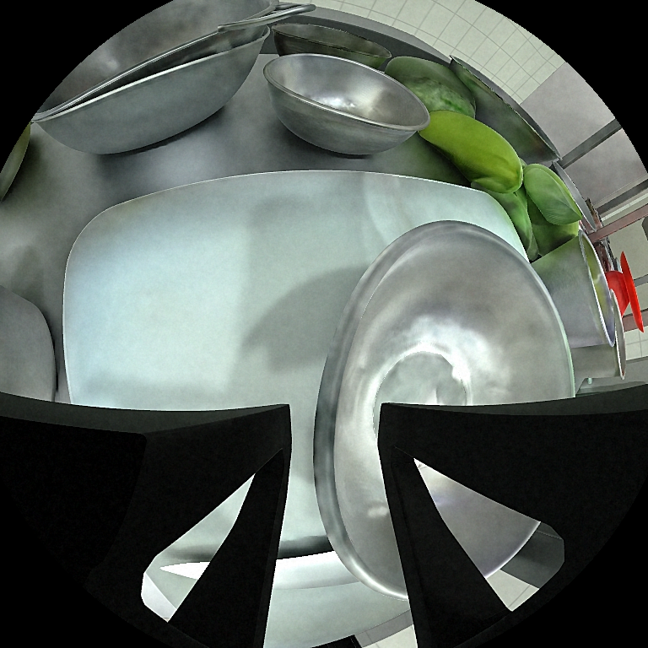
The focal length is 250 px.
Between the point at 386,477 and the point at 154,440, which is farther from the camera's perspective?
the point at 386,477

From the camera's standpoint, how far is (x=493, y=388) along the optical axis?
0.429 feet

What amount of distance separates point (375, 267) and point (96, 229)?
15.8 cm

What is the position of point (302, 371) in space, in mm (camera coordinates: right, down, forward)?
(-10, 22, 112)

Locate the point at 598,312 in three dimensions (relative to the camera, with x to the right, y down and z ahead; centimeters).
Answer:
(26.6, -1.1, 13.0)

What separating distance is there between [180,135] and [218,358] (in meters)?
0.214

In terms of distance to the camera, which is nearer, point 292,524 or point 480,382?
point 292,524

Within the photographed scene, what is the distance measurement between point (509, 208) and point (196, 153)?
33.3 cm

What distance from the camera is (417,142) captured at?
23.4cm

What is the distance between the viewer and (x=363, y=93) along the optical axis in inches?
7.43

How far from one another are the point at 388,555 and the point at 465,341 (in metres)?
0.123

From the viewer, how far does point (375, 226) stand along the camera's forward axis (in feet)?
0.465

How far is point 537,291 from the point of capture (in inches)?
3.88

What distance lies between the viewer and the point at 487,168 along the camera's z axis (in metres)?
0.197

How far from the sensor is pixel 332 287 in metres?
0.125

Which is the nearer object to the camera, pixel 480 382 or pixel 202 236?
pixel 202 236

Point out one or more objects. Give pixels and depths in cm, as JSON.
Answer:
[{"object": "green chayote", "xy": [449, 132], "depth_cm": 20.5}, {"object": "small steel bowl", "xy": [364, 109], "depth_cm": 20.1}]

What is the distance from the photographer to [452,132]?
203mm
